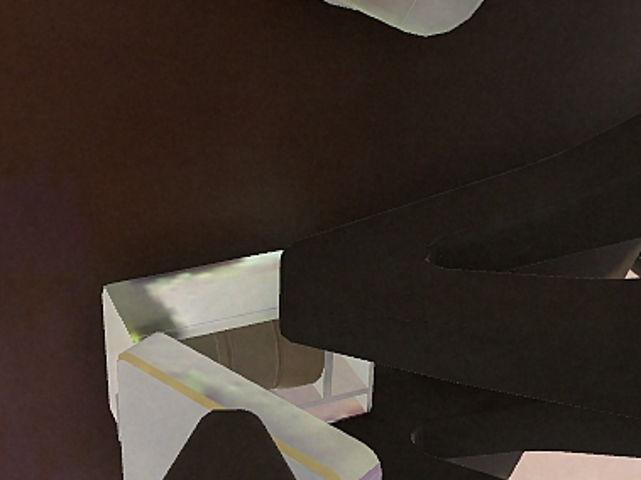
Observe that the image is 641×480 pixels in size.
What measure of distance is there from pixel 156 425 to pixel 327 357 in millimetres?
22

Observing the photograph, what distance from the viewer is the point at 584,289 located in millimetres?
106

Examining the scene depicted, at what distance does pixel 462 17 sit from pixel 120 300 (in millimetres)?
45

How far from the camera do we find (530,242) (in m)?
0.122

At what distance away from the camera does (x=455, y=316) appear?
10.5 centimetres

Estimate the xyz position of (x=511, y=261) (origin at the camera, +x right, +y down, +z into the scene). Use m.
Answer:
(0.020, 0.002, 0.123)

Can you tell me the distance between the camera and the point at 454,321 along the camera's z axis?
0.105m

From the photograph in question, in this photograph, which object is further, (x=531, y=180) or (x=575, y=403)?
(x=531, y=180)

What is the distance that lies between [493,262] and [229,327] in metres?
0.029

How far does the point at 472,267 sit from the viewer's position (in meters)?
0.121

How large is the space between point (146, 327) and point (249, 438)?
0.029 meters

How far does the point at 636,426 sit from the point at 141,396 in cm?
6.6

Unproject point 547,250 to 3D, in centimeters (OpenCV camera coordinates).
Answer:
(2.4, 0.1, 12.4)

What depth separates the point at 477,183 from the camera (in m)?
0.127

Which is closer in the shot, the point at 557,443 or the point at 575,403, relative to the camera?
the point at 575,403

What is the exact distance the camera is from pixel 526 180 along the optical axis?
4.95 inches

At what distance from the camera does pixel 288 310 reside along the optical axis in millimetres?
111

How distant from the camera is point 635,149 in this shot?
0.410 feet

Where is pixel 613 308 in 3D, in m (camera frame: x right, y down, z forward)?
(0.026, 0.006, 0.103)

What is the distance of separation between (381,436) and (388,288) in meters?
0.023
